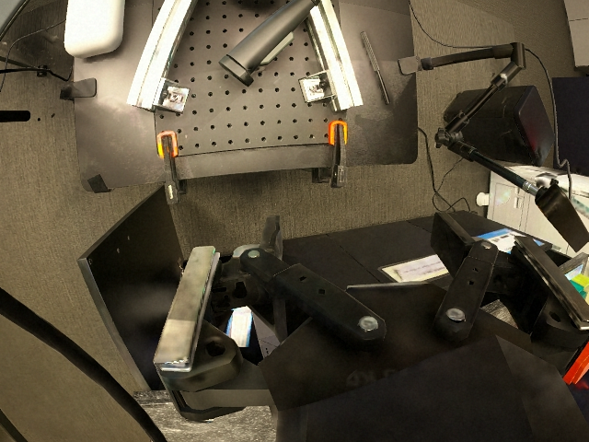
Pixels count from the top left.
From the viewpoint of this photo, the point at (433, 183) is 1.449 meters away.
From the look of it, the point at (90, 184) is 0.397 meters from the camera.
The range from the camera to the point at (180, 218) is 1.189 meters.
Relative to the camera, the point at (401, 303) sits at a depth of 0.089 meters.
The point at (121, 113) sits 0.384 meters from the camera.
The point at (90, 184) and the point at (433, 183) sit about 1.502 meters from each other.
The point at (182, 160) is at a depth of 0.429 meters.
